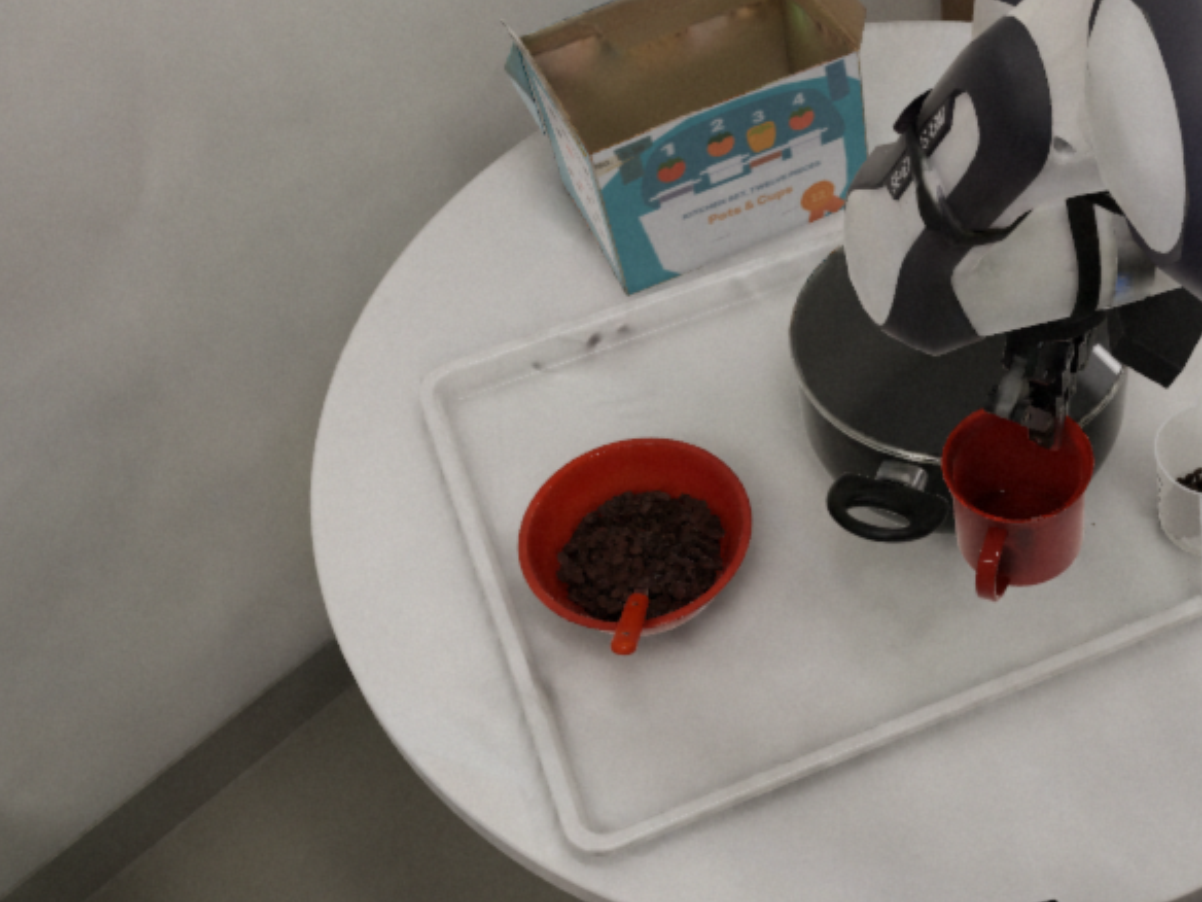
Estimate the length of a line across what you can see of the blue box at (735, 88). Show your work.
Actual size ≈ 28.1 cm
Edges: (556, 161), (862, 38)
Size in the image = sqrt((862 - 556)^2 + (161 - 38)^2) = 330 px
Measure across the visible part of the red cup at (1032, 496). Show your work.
Actual size ≈ 8.4 cm
Edges: (955, 513), (1088, 485)
Size in the image = sqrt((1088 - 955)^2 + (513 - 485)^2) = 136 px
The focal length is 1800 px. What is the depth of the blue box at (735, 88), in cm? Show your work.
Depth = focal length * actual size / size in the image = 1800 * 28.1 / 330 = 153.3 cm
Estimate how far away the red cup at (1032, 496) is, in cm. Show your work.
Depth = focal length * actual size / size in the image = 1800 * 8.4 / 136 = 111.2 cm
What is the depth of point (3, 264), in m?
1.50
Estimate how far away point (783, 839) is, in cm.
115.5
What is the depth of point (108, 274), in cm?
158.5
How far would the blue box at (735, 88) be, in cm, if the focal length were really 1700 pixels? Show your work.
Depth = focal length * actual size / size in the image = 1700 * 28.1 / 330 = 144.8 cm
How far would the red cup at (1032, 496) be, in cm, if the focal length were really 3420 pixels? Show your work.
Depth = focal length * actual size / size in the image = 3420 * 8.4 / 136 = 211.2 cm
